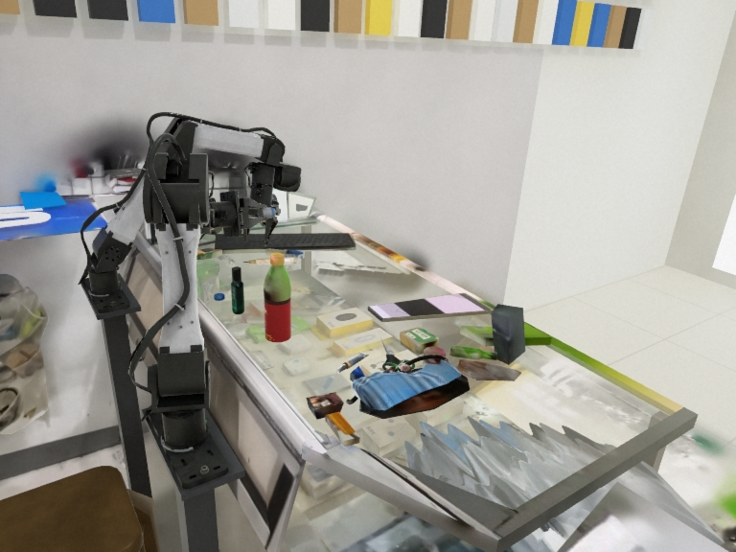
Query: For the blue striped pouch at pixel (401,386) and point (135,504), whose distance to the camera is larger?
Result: point (135,504)
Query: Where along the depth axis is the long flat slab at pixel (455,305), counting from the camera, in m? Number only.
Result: 1.36
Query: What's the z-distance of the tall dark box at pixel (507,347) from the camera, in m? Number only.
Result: 1.13
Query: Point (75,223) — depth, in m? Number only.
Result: 1.45
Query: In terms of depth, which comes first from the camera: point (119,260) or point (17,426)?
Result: point (119,260)
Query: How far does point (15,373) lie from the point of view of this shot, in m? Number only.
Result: 1.67
